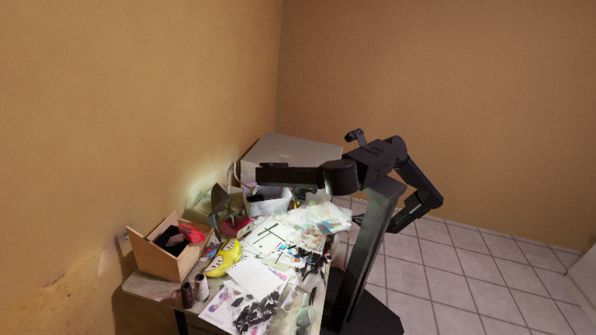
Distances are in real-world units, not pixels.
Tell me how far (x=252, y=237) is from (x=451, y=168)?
7.280 ft

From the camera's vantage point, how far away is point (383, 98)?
2441mm

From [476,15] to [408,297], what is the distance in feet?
7.298

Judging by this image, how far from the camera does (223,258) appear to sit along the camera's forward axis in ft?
3.765

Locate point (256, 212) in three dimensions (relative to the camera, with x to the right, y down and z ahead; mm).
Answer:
(-228, 249, 1435)

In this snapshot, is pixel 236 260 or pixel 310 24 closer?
pixel 236 260

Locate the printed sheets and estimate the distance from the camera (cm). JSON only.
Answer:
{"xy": [219, 304], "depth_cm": 98.5}

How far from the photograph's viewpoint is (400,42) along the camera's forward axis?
2.193 meters

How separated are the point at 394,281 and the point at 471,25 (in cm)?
211.0

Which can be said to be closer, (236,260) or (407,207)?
(236,260)

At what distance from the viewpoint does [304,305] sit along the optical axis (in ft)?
3.406

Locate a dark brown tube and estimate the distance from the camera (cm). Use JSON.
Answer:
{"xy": [185, 293], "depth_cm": 93.6}

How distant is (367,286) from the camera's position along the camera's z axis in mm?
2074

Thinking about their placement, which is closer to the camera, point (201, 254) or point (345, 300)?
point (201, 254)

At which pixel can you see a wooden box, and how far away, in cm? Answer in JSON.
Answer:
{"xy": [143, 255], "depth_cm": 102.7}

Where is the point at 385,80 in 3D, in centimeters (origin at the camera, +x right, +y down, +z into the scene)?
(78.9, -78.9, 236.3)

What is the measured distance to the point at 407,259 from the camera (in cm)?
235.9

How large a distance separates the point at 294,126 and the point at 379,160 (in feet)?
6.142

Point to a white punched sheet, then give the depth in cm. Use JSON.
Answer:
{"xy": [258, 284], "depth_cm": 106.1}

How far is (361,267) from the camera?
121.9cm

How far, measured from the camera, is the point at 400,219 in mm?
1412
